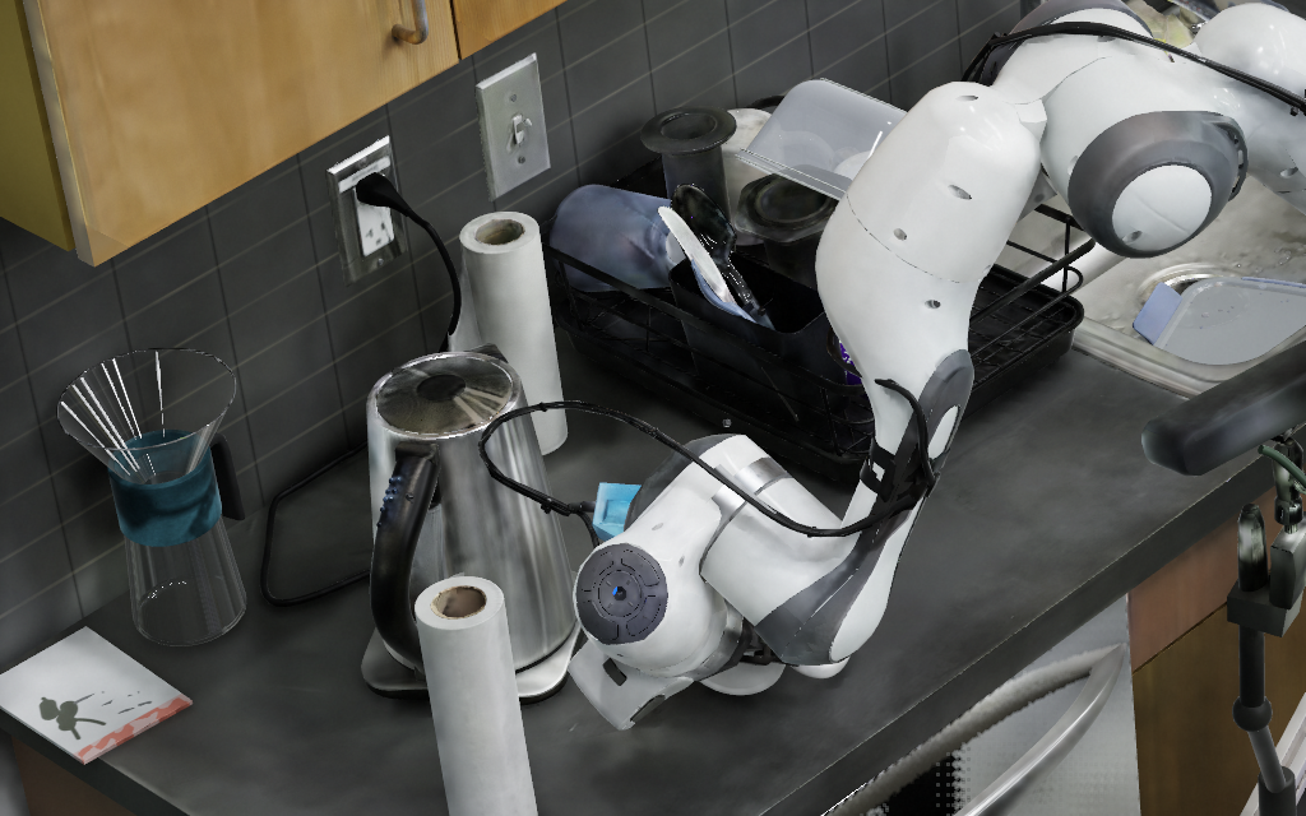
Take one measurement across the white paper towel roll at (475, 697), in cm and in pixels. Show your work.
Real span ≈ 6.3 cm
Endpoints: (431, 704), (517, 691)
Apparent span = √((517 - 431)² + (704 - 691)²) = 87 px
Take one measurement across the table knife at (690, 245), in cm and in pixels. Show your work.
Real span ≈ 9.2 cm
Endpoints: (665, 207), (729, 301)
Apparent span = √((729 - 665)² + (301 - 207)²) = 114 px
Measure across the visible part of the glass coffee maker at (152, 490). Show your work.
Real span ≈ 23.6 cm
Endpoints: (142, 349), (164, 644)
Apparent span = √((164 - 142)² + (644 - 349)²) = 296 px
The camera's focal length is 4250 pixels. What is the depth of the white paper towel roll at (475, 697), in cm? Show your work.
Distance = focal length × real span / apparent span = 4250 × 6.3 / 87 = 307.8 cm
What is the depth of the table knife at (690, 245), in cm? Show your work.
Distance = focal length × real span / apparent span = 4250 × 9.2 / 114 = 343.0 cm
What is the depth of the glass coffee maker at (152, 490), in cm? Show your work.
Distance = focal length × real span / apparent span = 4250 × 23.6 / 296 = 338.9 cm
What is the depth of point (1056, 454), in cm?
348.3
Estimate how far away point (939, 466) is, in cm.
290.5
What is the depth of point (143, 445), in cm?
336.7
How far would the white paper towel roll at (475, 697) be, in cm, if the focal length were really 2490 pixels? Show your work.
Distance = focal length × real span / apparent span = 2490 × 6.3 / 87 = 180.3 cm
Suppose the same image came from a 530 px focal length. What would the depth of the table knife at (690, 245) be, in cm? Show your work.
Distance = focal length × real span / apparent span = 530 × 9.2 / 114 = 42.8 cm
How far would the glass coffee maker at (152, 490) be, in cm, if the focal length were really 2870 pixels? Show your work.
Distance = focal length × real span / apparent span = 2870 × 23.6 / 296 = 228.8 cm
